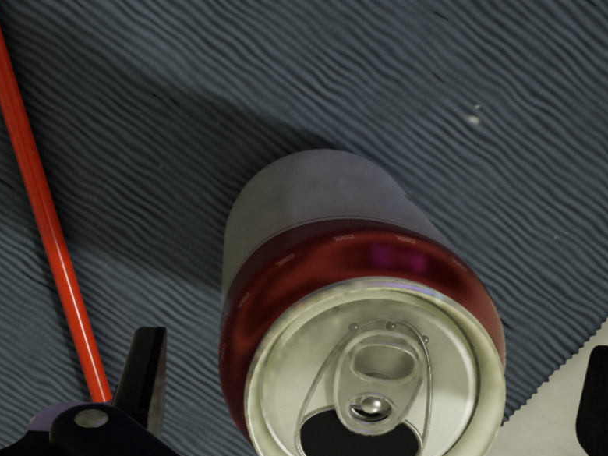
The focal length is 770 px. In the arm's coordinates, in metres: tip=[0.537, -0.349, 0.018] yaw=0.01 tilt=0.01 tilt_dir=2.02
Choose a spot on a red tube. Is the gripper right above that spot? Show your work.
Red tube: at (5, 72)
Where the gripper would land: (321, 232)
Offset right in the image ≈ -0.104 m
Offset up in the image ≈ 0.047 m
Image right, in the arm's axes = (cos(yaw), sin(yaw)) = (cos(0.01), sin(0.01)) = (1.000, 0.010)
Image up, in the arm's axes = (-sin(yaw), cos(yaw)) = (-0.010, 1.000)
Move = offset right × image right + offset up × image up = -0.104 × (1.000, 0.010) + 0.047 × (-0.010, 1.000) = (-0.104, 0.046) m
Target = tip + move = (0.537, -0.349) + (-0.104, 0.046) = (0.433, -0.303) m
Distance to move = √((-0.104)² + 0.046²) = 0.114 m
Lined up (within 0.02 m)? 0.114 ≥ 0.02, so no
